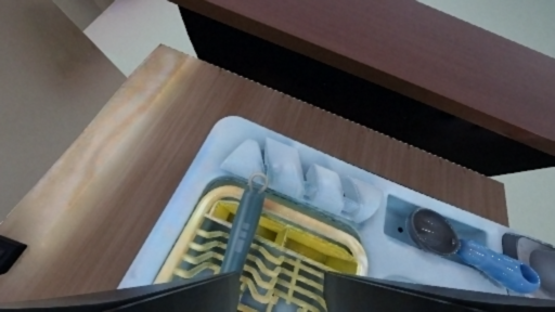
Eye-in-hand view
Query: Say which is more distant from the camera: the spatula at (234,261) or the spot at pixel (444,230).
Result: the spot at pixel (444,230)
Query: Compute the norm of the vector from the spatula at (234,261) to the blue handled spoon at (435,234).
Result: about 16.9cm
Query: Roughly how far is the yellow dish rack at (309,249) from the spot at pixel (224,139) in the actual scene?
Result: about 12.4cm
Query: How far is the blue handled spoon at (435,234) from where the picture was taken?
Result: about 14.9cm
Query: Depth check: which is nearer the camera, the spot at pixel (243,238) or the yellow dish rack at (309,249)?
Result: the spot at pixel (243,238)
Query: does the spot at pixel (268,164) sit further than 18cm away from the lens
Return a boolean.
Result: false
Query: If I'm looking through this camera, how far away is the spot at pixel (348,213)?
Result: about 13.8cm
